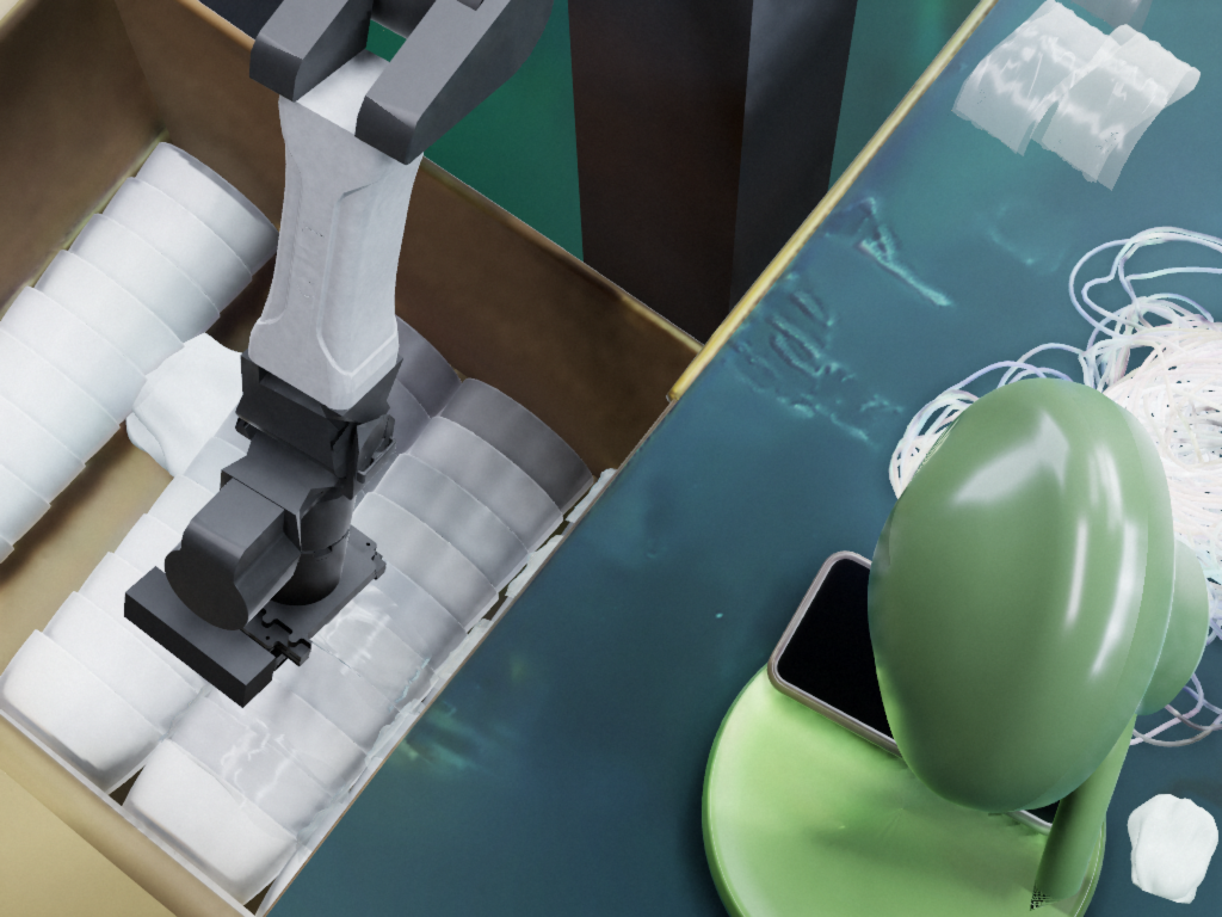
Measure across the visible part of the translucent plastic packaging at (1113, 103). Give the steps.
True size ≈ 4.6 cm
Opposite edges: (1082, 78), (1146, 130)
Size in pixels = sqrt((1146 - 1082)^2 + (130 - 78)^2) = 82 px
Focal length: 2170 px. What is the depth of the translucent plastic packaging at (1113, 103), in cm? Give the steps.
Distance = focal length * true size / size in pixels = 2170 * 4.6 / 82 = 121.7 cm
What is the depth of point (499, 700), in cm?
111.1
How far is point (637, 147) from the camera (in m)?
1.533
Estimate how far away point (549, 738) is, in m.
1.103
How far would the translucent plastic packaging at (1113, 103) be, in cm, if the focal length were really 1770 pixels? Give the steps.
Distance = focal length * true size / size in pixels = 1770 * 4.6 / 82 = 99.3 cm
